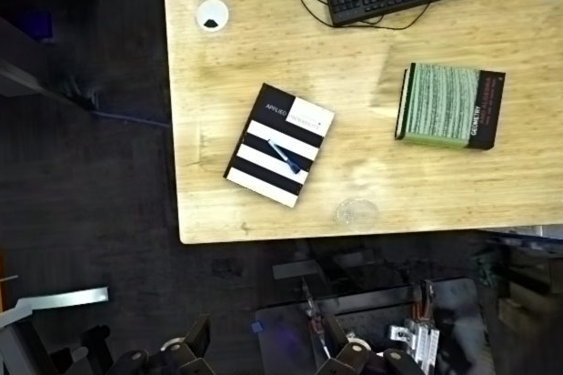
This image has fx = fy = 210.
### What 3D move, in the hand's own frame, puts the fingertips on the glass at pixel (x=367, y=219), in cm?
Right 24.0cm, up 6.8cm and forward 34.8cm

### What forward distance along the approach axis separates the fingertips from pixel (x=44, y=374), in cm?
11.0cm

### Compute the x-y correction (tool frame, no approach) needed to point the gripper at pixel (x=44, y=374). In cm, please.
Left 29.9cm and down 12.8cm

